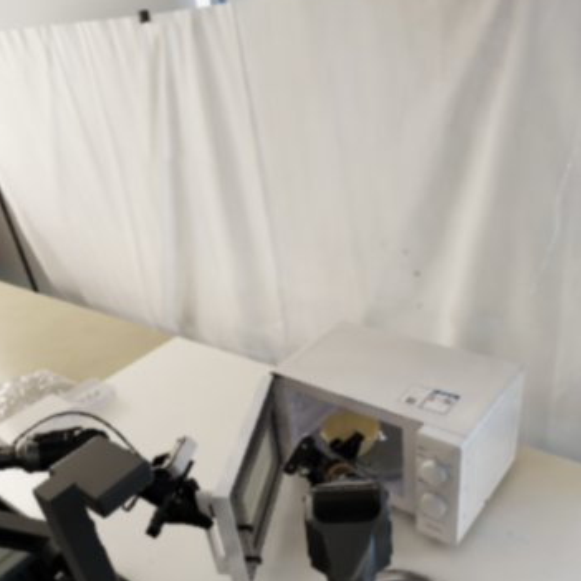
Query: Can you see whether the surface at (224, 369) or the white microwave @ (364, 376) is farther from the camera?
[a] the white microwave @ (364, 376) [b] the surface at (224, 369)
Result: b
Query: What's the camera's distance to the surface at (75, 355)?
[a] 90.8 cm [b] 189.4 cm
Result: b
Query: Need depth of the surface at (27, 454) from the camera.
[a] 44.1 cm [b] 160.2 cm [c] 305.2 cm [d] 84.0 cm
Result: d
